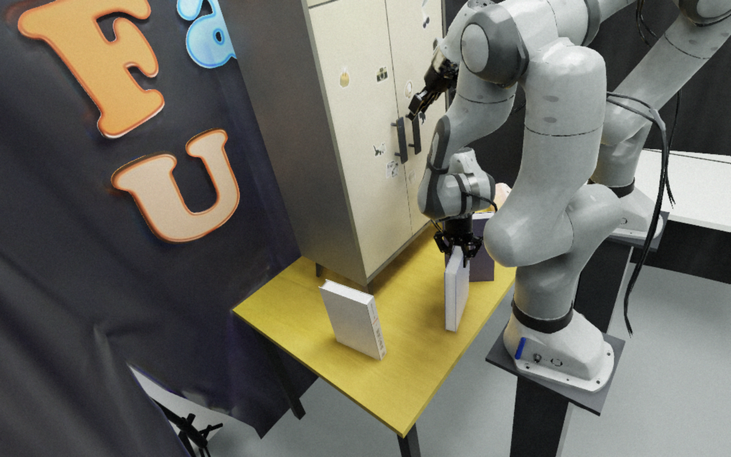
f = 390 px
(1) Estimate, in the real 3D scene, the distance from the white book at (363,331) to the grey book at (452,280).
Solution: Between the white book at (363,331) and the grey book at (452,280), the distance is 29.0 cm.
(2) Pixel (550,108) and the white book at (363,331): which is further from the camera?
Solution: Between the white book at (363,331) and pixel (550,108), the one that lies farther from the camera is the white book at (363,331).
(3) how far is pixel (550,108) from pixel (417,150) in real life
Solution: In the real scene, pixel (417,150) and pixel (550,108) are separated by 67.8 cm, point to point.
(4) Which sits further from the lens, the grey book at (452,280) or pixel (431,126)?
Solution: Of pixel (431,126) and the grey book at (452,280), the one with the larger depth is pixel (431,126).
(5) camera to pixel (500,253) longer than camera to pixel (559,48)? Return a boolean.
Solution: true
